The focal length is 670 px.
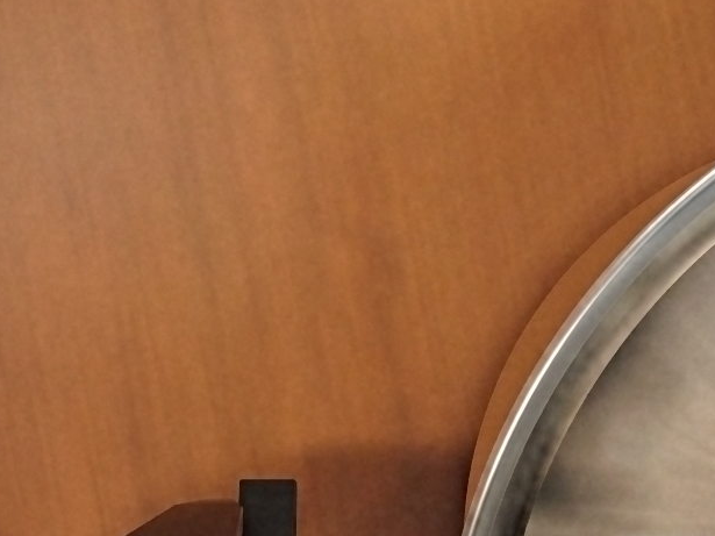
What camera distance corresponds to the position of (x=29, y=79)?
0.242ft

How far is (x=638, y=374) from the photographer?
0.244 ft

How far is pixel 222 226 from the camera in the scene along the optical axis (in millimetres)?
75

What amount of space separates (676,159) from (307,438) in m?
0.051

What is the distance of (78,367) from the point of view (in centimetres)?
7.7

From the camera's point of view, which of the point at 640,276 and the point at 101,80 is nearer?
the point at 640,276

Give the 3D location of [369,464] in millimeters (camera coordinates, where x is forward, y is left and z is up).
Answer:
(78, -1, -22)

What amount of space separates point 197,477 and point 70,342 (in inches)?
0.82

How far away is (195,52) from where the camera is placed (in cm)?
7.3

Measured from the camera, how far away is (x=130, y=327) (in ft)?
0.252

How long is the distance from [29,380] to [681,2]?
84 mm

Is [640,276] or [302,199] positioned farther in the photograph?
[302,199]

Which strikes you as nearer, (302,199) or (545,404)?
(545,404)

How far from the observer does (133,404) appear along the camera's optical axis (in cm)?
7.8

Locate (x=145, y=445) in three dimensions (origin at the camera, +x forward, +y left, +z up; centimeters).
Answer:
(7.8, 2.4, -2.0)

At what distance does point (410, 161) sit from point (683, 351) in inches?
1.43

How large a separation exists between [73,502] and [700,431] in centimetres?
7.0

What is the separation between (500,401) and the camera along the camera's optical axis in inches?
2.63

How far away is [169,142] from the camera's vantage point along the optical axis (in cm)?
7.4

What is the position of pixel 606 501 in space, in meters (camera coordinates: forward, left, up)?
(0.076, -0.027, -0.025)
